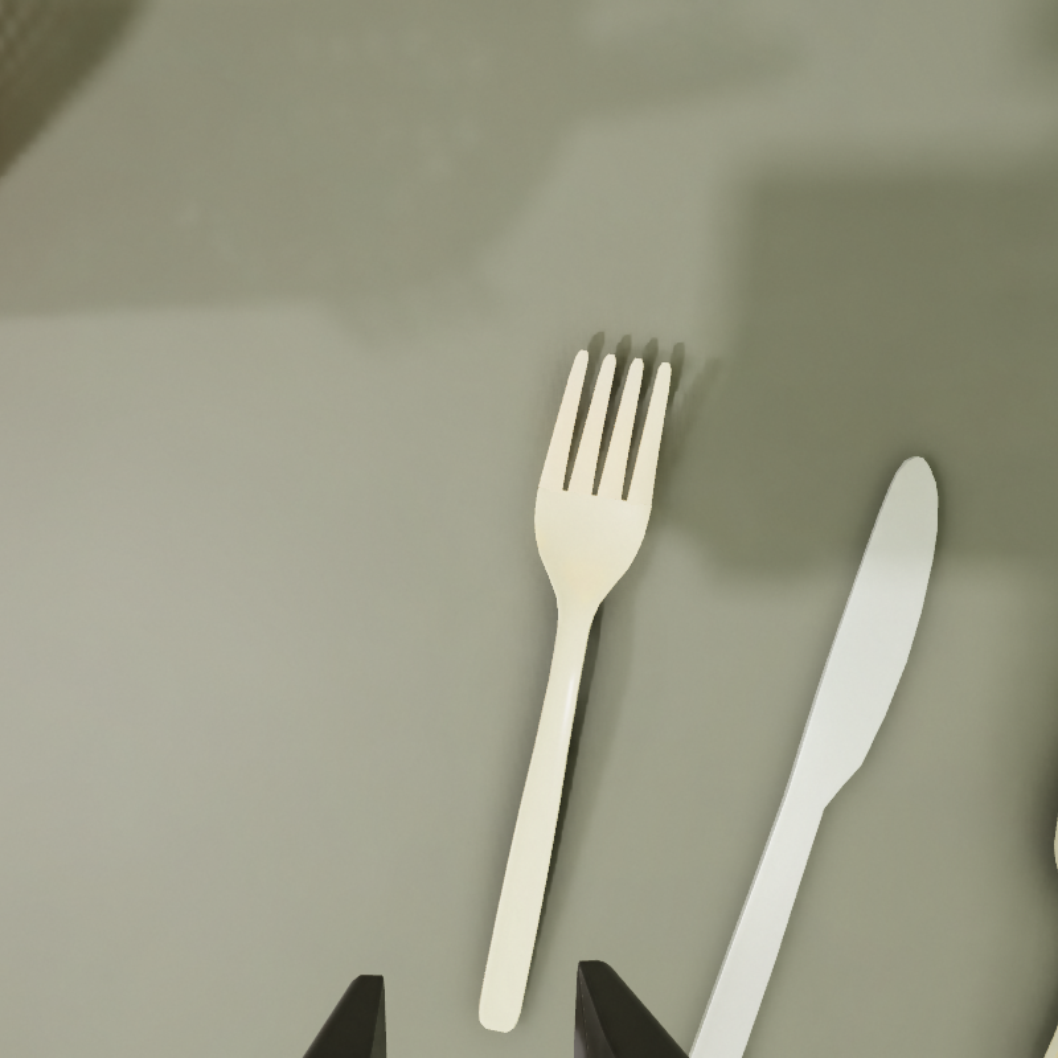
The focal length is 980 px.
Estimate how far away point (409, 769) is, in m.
0.225
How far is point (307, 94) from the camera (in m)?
0.202
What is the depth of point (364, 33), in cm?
19.9
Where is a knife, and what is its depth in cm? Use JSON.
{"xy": [877, 636], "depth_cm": 21.1}
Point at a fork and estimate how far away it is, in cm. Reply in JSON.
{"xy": [571, 530], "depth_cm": 21.2}
